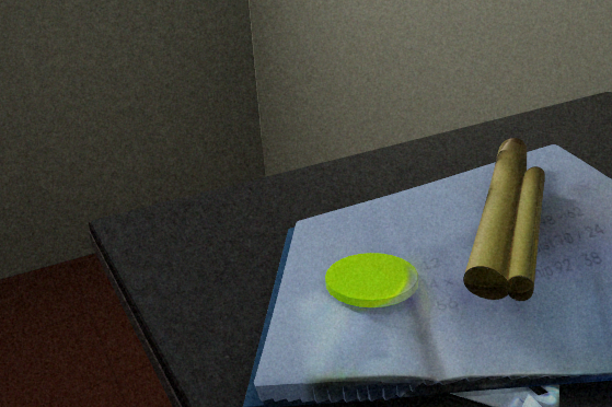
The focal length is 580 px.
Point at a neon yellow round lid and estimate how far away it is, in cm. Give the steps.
Location: (396, 282)
Edges: (325, 280), (418, 280)
Size in pixels = 418 - 325 = 93 px
True size ≈ 6.9 cm
Depth = focal length · true size / size in pixels = 580 · 6.9 / 93 = 43.0 cm
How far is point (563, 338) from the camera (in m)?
0.391
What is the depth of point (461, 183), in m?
0.590
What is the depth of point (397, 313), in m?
0.413
